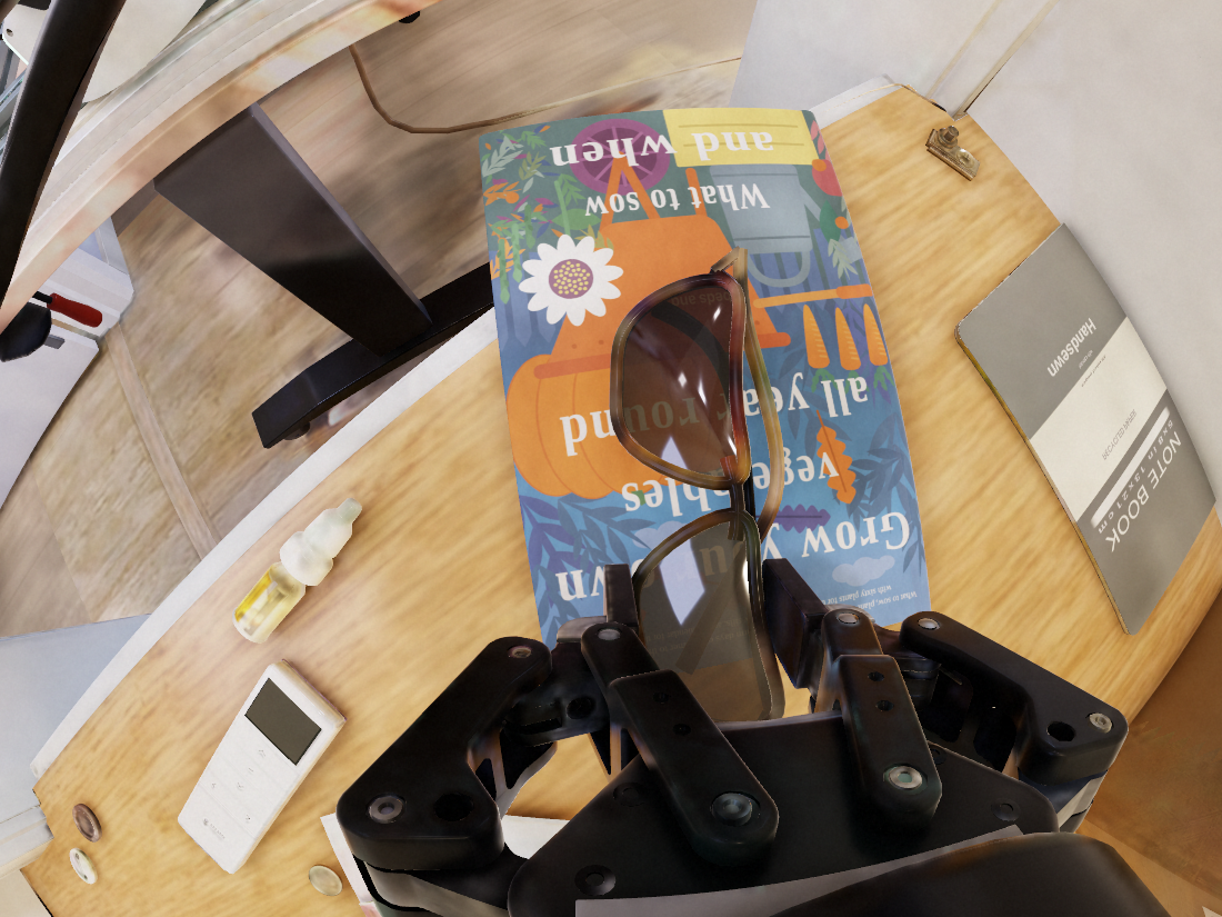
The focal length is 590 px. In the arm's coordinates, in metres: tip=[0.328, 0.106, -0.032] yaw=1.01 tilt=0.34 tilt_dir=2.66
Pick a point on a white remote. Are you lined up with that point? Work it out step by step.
White remote: at (292, 718)
Where the gripper would land: (678, 577)
Error right in the picture ≈ -0.171 m
Error up in the picture ≈ -0.067 m
Picture right, in the arm's axes = (cos(yaw), sin(yaw)) = (cos(1.01), sin(1.01)) = (0.532, 0.847)
Picture up, in the arm's axes = (-sin(yaw), cos(yaw)) = (-0.847, 0.532)
Move = error right · picture right + error up · picture up = -0.171 · (0.532, 0.847) + (-0.067) · (-0.847, 0.532) = (-0.034, -0.180) m
Goal = tip + move = (0.328, 0.106) + (-0.034, -0.180) = (0.294, -0.074) m
Length of the move = √((-0.034)² + (-0.180)²) = 0.183 m
Lined up (within 0.02 m)? 0.183 ≥ 0.02, so no
